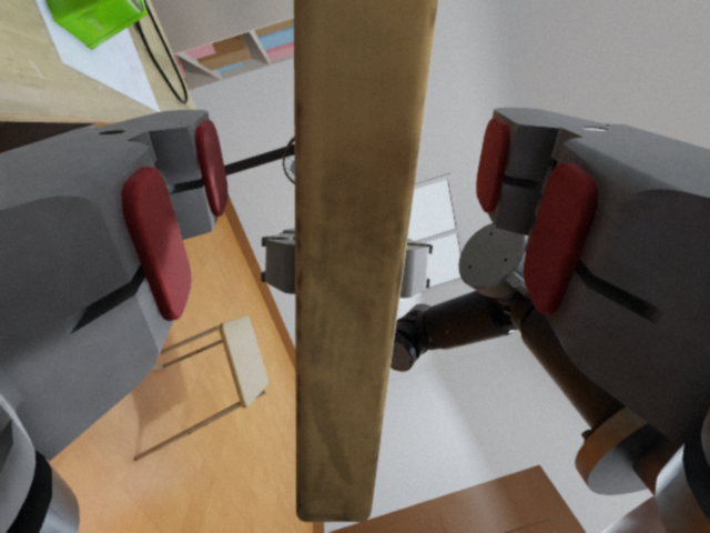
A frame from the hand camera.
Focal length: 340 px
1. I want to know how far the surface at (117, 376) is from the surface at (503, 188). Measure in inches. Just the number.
4.5
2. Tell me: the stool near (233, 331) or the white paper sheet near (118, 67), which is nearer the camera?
white paper sheet
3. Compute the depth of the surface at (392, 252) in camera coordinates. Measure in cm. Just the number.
15.3
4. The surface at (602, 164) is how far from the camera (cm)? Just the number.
6.2
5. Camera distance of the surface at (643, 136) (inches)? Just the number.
3.1
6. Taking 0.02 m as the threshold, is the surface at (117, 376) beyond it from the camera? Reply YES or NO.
YES
